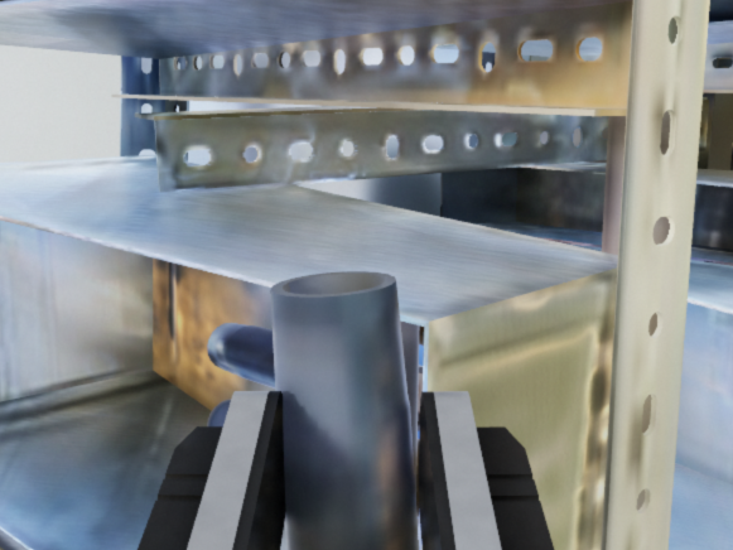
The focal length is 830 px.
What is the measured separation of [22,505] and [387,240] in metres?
0.199

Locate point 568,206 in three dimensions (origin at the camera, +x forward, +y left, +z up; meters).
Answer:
(0.549, -0.134, 0.046)

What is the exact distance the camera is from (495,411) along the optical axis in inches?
7.53

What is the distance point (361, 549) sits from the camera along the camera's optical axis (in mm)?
123

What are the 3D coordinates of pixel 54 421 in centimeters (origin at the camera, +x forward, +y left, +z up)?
(41.1, 15.3, -7.2)

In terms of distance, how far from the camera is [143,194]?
1.048 ft

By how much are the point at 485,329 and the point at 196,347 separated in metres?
0.277

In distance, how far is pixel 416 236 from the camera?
0.810ft

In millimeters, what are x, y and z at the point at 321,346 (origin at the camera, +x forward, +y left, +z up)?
(118, 6, -10)

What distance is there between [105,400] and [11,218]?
186 millimetres

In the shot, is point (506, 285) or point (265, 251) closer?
point (506, 285)

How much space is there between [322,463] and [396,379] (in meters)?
0.016

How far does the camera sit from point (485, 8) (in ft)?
0.760

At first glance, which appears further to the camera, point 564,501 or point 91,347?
point 91,347

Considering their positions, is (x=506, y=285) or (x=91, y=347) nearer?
(x=506, y=285)

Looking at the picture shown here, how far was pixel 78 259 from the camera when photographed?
0.440 m

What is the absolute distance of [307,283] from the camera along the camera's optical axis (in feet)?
0.434

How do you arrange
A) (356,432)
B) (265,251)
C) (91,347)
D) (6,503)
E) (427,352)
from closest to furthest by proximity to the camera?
(356,432), (427,352), (265,251), (6,503), (91,347)

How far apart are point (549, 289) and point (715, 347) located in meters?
0.315

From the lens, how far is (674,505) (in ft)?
1.425

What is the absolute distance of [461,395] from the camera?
0.389 ft

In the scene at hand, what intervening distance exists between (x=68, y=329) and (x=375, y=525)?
1.186ft

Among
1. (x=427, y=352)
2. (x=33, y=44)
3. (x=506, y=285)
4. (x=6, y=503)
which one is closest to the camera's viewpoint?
(x=427, y=352)
